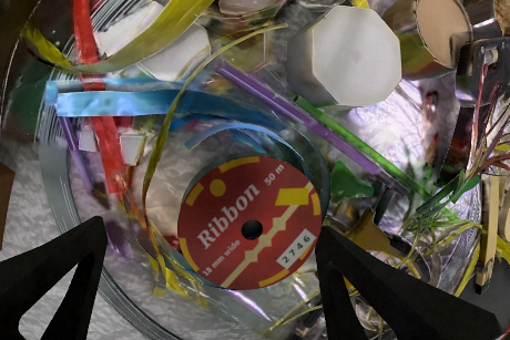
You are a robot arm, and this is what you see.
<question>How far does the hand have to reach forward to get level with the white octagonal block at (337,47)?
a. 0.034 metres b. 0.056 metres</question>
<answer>b</answer>
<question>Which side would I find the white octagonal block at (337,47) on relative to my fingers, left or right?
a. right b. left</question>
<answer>a</answer>
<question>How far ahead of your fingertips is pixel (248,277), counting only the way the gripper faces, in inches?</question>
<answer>0.8 inches.</answer>
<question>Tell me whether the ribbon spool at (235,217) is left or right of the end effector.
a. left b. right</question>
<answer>b</answer>
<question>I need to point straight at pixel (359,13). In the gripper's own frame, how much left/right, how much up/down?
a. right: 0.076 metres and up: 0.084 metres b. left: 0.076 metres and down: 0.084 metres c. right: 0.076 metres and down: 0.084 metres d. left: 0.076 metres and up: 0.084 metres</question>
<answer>a</answer>
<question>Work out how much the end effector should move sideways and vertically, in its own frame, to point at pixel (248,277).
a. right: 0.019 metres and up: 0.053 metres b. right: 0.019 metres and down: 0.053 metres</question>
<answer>b</answer>
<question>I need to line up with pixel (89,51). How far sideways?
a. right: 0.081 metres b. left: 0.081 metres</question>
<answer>b</answer>
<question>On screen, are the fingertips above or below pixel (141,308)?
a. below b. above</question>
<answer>b</answer>
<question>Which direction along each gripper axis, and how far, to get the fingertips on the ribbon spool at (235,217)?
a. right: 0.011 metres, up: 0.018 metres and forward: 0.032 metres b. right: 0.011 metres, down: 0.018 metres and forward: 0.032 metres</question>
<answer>b</answer>
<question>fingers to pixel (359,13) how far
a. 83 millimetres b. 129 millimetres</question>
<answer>b</answer>
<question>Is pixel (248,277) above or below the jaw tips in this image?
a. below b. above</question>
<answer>a</answer>
